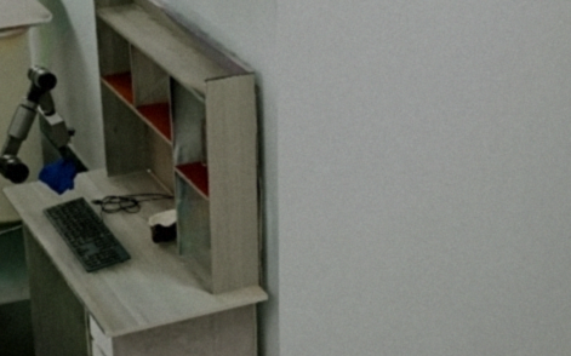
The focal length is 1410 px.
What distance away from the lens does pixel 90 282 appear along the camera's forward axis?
3.884m

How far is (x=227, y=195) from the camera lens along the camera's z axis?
3.708 metres

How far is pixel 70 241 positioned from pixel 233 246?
1.862 feet

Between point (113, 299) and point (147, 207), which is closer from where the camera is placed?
point (113, 299)

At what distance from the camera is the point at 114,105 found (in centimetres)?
445.5

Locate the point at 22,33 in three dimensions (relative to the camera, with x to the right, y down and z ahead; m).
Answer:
(-0.920, -0.507, 4.943)

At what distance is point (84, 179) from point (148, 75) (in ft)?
1.846

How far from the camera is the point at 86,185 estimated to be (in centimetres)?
448.0

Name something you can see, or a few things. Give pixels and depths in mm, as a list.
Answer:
- black keyboard (95, 254): 3996 mm
- blue cloth (49, 176): 4343 mm

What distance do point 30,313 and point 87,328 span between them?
0.814 m

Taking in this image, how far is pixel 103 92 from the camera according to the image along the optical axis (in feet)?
14.508

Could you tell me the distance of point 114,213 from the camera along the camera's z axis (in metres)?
4.287

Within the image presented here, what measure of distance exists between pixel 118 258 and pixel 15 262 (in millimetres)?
1089

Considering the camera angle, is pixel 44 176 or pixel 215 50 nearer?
pixel 215 50

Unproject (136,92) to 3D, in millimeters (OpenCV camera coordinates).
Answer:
(-436, -250, 4121)

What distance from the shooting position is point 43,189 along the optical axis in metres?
4.459

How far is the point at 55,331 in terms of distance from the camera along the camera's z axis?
464.9 cm
